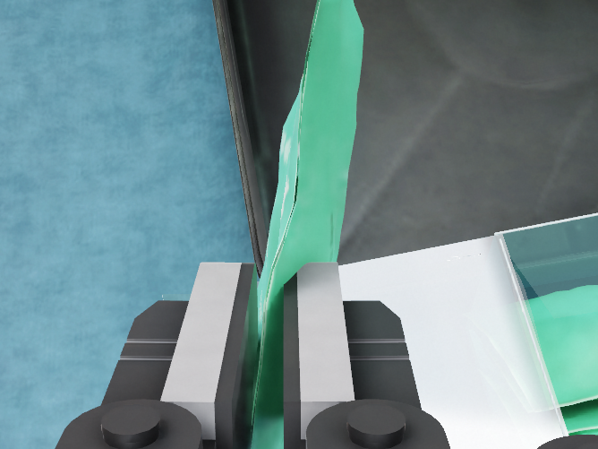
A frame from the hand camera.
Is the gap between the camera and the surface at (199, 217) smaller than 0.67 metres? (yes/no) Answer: yes
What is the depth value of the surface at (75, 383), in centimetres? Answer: Looks like 40 centimetres.
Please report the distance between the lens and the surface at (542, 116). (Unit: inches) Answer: It's 17 inches away.
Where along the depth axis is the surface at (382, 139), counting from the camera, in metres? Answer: That's 0.44 metres.
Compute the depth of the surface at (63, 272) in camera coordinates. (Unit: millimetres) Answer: The camera is 420 millimetres from the surface at (63, 272).
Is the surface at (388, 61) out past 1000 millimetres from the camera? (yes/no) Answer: no
